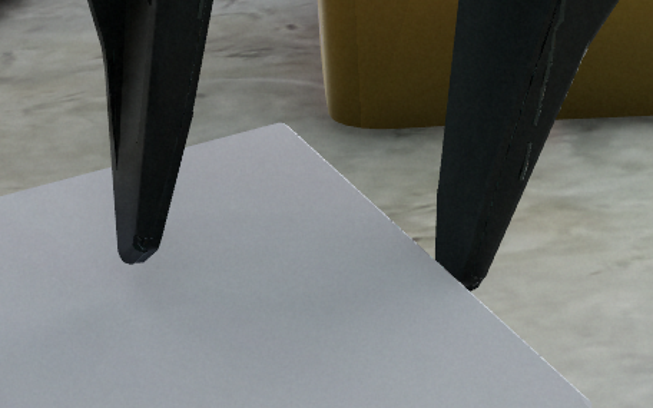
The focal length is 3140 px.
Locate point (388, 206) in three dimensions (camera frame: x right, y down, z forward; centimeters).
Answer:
(1.3, 0.1, 64.6)

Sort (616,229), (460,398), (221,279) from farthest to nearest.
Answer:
(616,229) → (221,279) → (460,398)

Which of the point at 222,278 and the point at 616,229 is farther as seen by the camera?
the point at 616,229

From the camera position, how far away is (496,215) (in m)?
0.41

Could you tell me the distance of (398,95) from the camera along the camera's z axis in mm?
685

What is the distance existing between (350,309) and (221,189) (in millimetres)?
41

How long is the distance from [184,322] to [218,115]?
1.005 feet

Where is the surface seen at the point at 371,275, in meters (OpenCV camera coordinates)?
(0.006, 0.009, 0.411)

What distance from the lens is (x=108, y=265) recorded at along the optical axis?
417 millimetres

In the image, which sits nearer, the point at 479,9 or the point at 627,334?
the point at 479,9

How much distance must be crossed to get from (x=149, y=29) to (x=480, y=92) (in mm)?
50

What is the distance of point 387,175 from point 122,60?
25.6 centimetres

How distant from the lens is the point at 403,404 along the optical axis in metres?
0.38

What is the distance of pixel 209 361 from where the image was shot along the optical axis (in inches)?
15.44

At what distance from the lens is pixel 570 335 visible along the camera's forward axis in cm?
58.0

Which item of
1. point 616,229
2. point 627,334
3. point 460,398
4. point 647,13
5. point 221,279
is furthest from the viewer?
point 647,13

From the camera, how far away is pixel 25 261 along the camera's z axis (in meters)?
0.42

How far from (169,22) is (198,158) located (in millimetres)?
64

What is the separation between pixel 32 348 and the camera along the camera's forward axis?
39.7 cm

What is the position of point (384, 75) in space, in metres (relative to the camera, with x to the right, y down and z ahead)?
(0.013, -0.028, 0.684)

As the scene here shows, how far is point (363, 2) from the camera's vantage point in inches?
26.72

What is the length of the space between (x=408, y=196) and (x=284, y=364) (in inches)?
10.32
